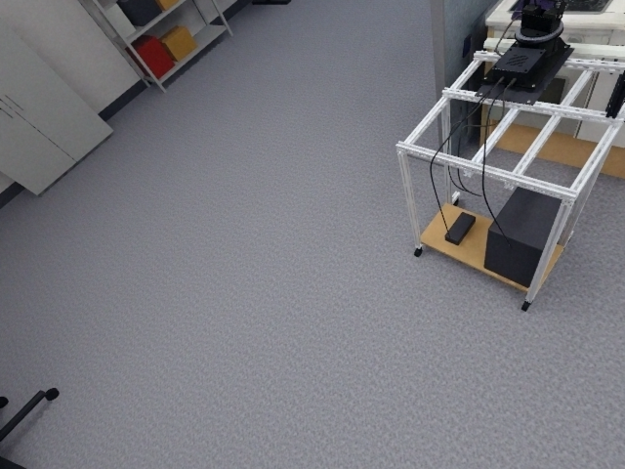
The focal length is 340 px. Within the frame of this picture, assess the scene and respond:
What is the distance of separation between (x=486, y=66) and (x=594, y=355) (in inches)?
43.46

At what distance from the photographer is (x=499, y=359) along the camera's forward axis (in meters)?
1.162

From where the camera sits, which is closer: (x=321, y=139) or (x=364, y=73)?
(x=321, y=139)

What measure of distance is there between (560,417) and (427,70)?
2.005m

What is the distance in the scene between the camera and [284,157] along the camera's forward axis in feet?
7.201

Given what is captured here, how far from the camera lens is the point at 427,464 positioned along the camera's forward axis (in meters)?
1.070

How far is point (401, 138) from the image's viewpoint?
6.317 ft

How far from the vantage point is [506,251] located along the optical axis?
42.92 inches

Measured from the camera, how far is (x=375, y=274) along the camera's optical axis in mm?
1504

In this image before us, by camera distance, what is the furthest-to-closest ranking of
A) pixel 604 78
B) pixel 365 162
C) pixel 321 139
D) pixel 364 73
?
1. pixel 364 73
2. pixel 321 139
3. pixel 365 162
4. pixel 604 78

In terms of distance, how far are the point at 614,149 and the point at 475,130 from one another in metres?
0.595

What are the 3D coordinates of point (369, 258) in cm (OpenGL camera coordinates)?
(26.6, -11.1, -155.9)

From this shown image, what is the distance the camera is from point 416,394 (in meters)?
1.189

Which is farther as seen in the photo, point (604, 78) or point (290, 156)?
point (290, 156)

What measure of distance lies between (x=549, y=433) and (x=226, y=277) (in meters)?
1.460

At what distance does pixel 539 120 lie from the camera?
135.1 centimetres

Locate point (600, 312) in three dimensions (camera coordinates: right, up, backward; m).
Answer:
(0.977, -0.264, -1.138)

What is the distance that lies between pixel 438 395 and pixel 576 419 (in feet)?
1.274

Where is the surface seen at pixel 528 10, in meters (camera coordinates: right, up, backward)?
(0.592, 0.614, -0.917)

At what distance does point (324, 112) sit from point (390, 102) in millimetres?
449

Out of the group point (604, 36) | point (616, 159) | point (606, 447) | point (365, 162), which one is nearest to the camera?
point (606, 447)

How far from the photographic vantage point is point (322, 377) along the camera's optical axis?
133.1 centimetres

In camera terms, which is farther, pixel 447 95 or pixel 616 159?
pixel 616 159
